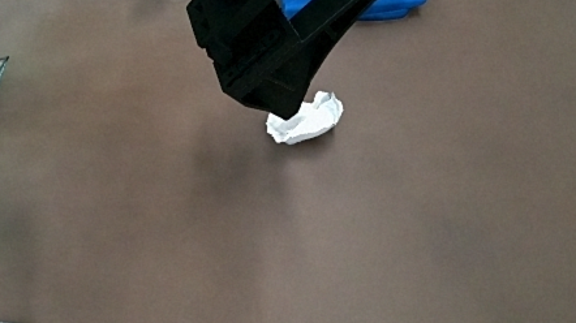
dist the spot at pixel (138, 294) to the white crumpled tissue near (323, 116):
25.2 centimeters
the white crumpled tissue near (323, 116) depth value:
31.8 centimeters
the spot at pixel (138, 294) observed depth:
26.7 centimeters
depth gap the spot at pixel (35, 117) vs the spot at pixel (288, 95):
13.9 centimeters
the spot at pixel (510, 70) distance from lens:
41.8 centimeters
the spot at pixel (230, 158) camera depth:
34.5 centimeters
